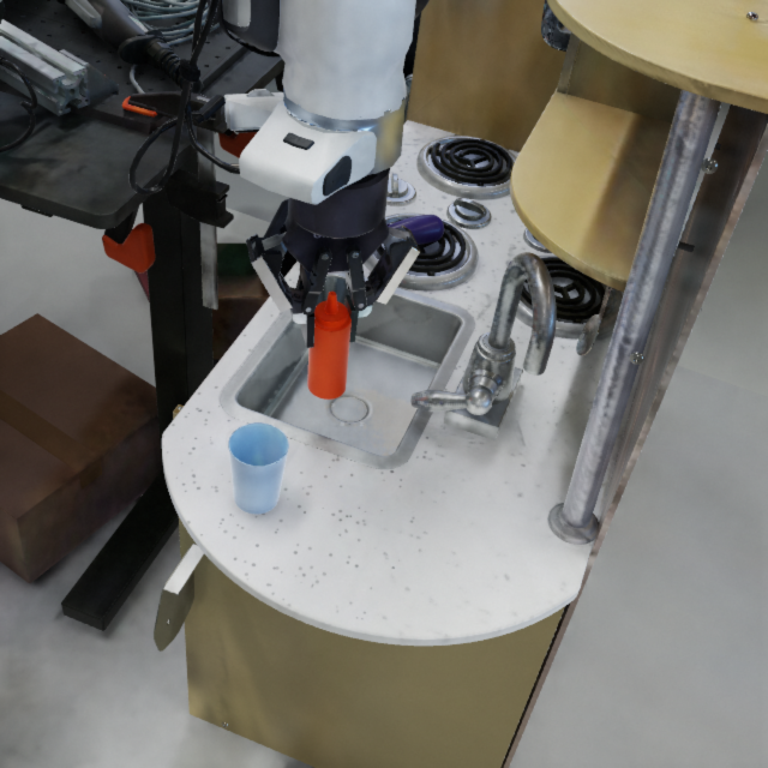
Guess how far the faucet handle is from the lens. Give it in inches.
Roughly 35.8 inches
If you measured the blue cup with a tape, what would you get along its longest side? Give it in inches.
Roughly 3.0 inches
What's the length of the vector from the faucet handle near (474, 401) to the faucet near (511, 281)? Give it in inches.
Roughly 4.5 inches
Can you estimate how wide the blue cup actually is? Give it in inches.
Roughly 1.7 inches
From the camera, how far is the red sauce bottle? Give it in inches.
Roughly 34.5 inches
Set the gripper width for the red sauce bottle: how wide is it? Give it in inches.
Roughly 1.2 inches
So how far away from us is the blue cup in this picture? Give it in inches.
Roughly 33.9 inches
